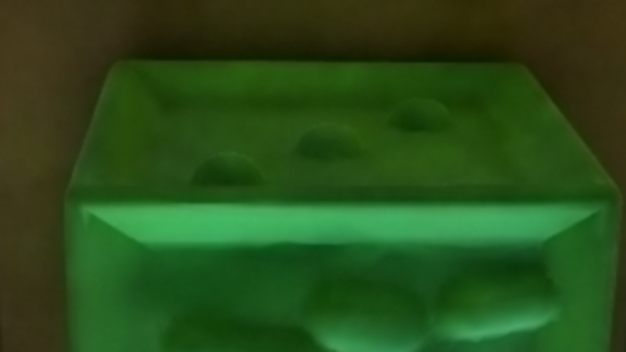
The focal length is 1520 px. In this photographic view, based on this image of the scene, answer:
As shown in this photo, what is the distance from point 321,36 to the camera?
0.201 m

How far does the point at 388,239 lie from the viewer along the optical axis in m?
0.154

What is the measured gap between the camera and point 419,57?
20.2 cm

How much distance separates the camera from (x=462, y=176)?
166 mm

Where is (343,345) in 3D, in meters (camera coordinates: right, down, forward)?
(0.003, 0.017, 0.156)

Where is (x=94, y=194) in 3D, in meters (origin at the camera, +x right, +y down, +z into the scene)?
(-0.021, 0.002, 0.147)

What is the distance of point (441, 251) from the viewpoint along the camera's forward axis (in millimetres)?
155

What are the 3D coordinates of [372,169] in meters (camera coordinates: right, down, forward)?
(0.007, -0.001, 0.169)

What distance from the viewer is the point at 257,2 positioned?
19.9 cm

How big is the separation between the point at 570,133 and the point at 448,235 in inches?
0.91

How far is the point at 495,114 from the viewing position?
0.617ft

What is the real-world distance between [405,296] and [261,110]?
0.044 m

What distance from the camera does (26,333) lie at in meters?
0.212

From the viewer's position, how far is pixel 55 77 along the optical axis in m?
0.201
